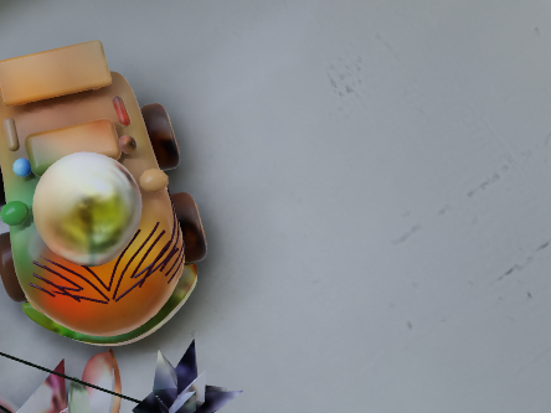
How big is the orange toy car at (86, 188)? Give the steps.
True size ≈ 12.7 cm
Opposite edges: (56, 48), (121, 344)
Size in the image = √((121 − 56)² + (344 − 48)²) = 303 px
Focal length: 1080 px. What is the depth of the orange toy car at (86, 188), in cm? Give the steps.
Distance = focal length × true size / size in the image = 1080 × 12.7 / 303 = 45.3 cm
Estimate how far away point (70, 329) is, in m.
0.449
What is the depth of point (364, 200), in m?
0.491
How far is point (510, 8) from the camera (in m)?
0.515
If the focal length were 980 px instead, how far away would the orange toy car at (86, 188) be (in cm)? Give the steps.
Distance = focal length × true size / size in the image = 980 × 12.7 / 303 = 41.1 cm
